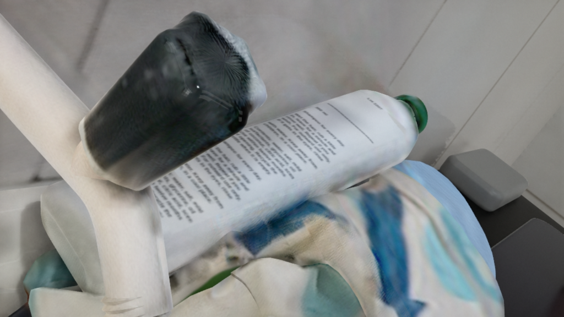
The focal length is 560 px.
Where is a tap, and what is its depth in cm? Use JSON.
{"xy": [157, 131], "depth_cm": 11.1}
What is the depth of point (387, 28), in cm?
44.6
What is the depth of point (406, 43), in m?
0.49
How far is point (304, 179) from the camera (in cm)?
32.3
